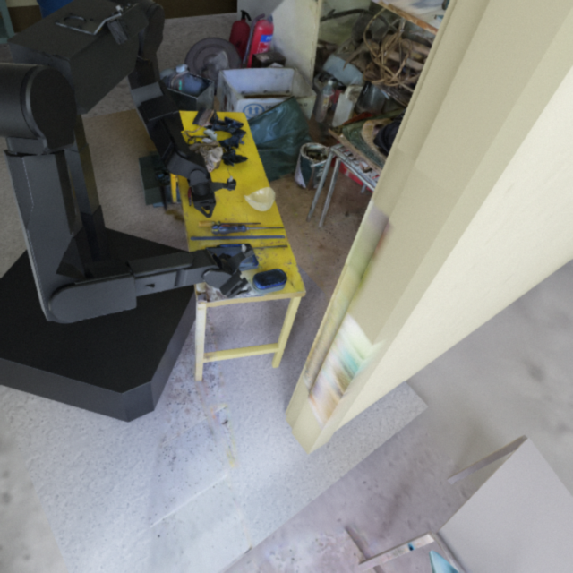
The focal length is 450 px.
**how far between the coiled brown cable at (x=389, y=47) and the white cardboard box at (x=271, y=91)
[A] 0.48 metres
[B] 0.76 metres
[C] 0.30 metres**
B

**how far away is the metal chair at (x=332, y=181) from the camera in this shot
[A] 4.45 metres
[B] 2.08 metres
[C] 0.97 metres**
B

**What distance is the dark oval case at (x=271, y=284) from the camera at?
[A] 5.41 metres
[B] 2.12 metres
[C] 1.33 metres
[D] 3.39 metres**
C

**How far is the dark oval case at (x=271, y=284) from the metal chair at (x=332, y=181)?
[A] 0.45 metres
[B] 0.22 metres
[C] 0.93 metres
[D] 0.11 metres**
C

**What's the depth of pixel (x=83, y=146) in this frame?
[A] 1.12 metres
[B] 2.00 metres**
A

